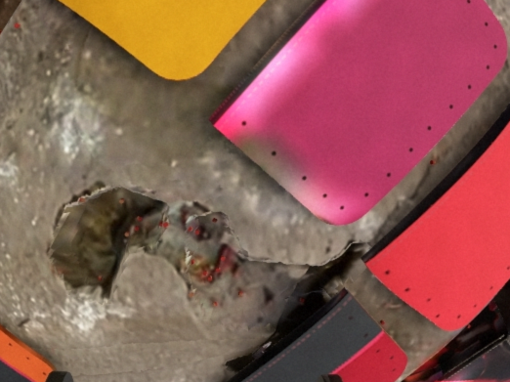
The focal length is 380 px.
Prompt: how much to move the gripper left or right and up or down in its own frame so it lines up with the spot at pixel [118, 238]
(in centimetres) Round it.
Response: 4 to the left, then 3 up

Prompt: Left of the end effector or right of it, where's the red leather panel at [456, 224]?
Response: right

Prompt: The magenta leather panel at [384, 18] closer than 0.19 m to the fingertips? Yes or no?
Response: yes

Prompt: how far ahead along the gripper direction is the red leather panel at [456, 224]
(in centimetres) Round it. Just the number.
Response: 3

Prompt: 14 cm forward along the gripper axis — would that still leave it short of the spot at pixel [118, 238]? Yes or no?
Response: no

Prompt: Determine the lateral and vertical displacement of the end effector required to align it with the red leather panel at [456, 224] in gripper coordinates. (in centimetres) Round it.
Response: 11 to the right, then 4 up

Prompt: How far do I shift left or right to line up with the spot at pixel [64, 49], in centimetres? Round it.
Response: 5 to the left

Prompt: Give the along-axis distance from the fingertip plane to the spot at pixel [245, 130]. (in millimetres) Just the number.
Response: 33

